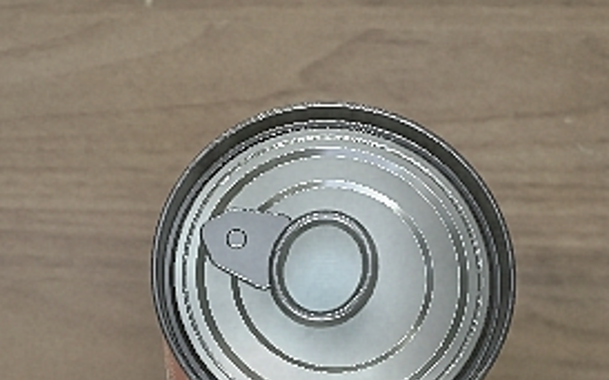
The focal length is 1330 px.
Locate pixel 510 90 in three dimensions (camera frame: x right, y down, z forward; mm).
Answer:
(58, -28, 376)

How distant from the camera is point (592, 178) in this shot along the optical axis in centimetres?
36.8

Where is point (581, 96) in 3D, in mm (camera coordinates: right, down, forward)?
(78, -26, 377)

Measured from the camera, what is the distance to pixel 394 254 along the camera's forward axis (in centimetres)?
25.2

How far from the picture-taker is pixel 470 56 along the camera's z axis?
379 mm

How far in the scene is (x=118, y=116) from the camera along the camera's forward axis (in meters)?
0.365

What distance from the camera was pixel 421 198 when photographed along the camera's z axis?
25.6cm

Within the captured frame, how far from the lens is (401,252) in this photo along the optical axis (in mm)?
252

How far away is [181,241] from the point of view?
0.815 feet

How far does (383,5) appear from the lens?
0.384 meters

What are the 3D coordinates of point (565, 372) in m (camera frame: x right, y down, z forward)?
(0.068, 0.047, 0.346)

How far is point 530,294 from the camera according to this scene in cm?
35.4

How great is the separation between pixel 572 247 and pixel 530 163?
26mm
